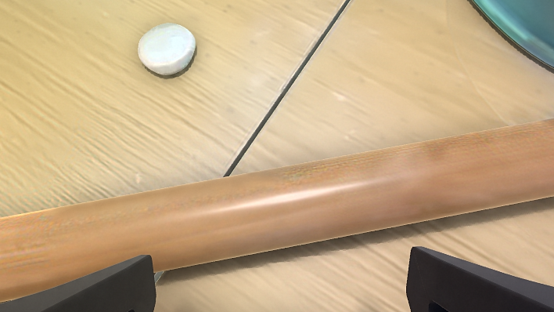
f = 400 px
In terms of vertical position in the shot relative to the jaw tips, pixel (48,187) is further up.
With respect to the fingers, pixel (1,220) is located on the left.
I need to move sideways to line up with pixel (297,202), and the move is 0.6 cm to the right.
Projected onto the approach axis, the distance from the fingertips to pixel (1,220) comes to 4.0 cm.
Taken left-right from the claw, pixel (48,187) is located 10.0 cm to the left.
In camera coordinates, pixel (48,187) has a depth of 17.4 cm.
